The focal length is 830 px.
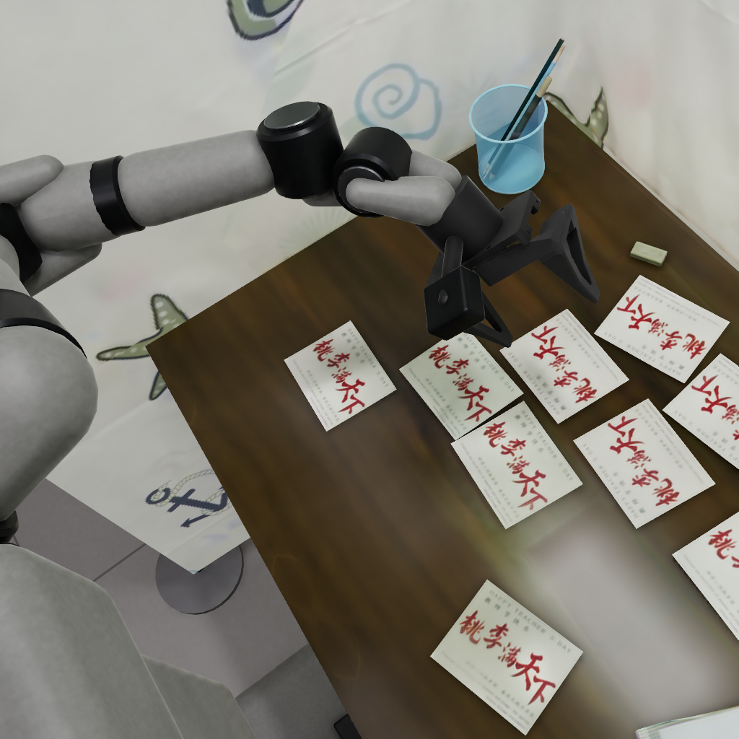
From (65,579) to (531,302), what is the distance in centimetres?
62.3

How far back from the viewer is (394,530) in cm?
84.2

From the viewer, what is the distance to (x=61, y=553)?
67.64 inches

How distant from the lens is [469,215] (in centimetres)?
64.6

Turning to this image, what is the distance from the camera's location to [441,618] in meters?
0.794

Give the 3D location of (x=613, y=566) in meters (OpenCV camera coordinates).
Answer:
(0.232, 0.188, 0.786)

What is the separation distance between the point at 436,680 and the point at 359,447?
0.250 m

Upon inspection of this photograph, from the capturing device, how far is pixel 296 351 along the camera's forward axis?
96.2 centimetres

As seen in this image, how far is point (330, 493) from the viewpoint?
87.4cm

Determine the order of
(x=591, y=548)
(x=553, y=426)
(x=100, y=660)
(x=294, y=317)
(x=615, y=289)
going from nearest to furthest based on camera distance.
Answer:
(x=100, y=660), (x=591, y=548), (x=553, y=426), (x=615, y=289), (x=294, y=317)

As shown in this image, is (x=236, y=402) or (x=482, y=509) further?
(x=236, y=402)

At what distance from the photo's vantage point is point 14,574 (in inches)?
16.55

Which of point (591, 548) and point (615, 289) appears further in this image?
point (615, 289)

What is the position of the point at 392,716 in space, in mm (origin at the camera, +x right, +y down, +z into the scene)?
(21, 320, 762)

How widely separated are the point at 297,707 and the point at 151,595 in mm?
469

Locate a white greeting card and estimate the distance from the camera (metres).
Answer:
[479,646], 0.773 metres

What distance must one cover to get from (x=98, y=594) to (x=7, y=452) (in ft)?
0.336

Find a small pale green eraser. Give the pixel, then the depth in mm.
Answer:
(649, 255), 924 mm

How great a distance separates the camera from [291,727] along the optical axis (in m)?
1.294
